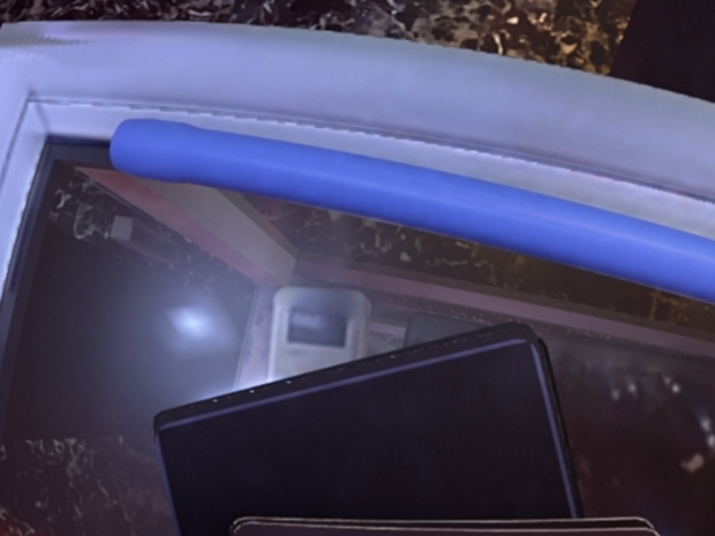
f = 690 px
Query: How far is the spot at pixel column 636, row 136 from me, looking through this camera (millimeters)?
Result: That's 116 mm.
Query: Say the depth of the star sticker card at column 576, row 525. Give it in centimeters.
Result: Its depth is about 9.3 cm.
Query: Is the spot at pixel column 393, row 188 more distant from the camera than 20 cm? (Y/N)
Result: N
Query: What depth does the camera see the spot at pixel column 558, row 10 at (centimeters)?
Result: Looks like 119.4 cm.
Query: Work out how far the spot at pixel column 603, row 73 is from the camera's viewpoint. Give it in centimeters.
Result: I'd estimate 115.3 cm.
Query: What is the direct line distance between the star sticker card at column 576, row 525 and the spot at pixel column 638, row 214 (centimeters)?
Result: Roughly 5.4 cm in a straight line.
